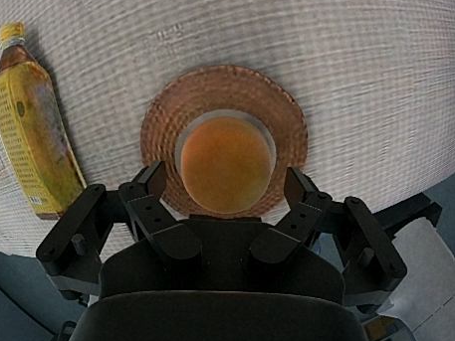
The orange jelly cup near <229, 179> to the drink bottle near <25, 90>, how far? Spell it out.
One hundred ninety-one millimetres.
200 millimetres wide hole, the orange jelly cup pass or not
Yes.
